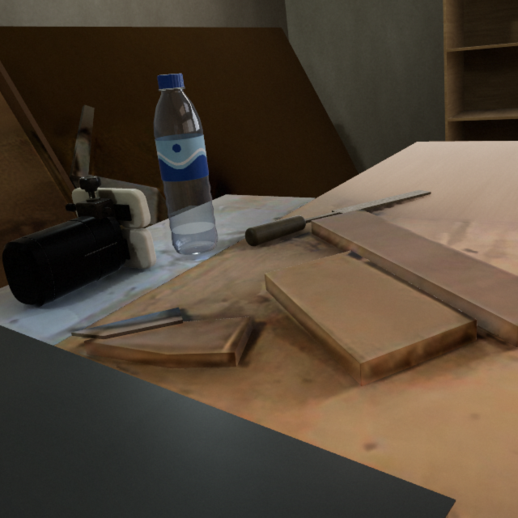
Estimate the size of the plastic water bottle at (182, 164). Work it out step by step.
Real span ≈ 20.3 cm
Opposite edges: (172, 88), (195, 254)
Apparent span = sqrt((195 - 172)^2 + (254 - 88)^2) = 168 px
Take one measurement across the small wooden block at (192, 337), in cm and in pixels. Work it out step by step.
Real span ≈ 13.9 cm
Opposite edges: (90, 337), (248, 337)
Apparent span = 248 - 90 = 158 px
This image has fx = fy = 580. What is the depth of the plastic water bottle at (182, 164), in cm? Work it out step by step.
Distance = focal length * real span / apparent span = 580 * 20.3 / 168 = 70.1 cm
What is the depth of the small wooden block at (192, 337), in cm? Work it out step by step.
Distance = focal length * real span / apparent span = 580 * 13.9 / 158 = 51.0 cm
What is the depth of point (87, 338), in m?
0.54
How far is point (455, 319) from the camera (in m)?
0.48
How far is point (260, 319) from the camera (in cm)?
55.2
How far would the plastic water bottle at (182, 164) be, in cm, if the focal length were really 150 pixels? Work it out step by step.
Distance = focal length * real span / apparent span = 150 * 20.3 / 168 = 18.1 cm
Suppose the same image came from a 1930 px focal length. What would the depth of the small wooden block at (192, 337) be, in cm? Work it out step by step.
Distance = focal length * real span / apparent span = 1930 * 13.9 / 158 = 169.8 cm
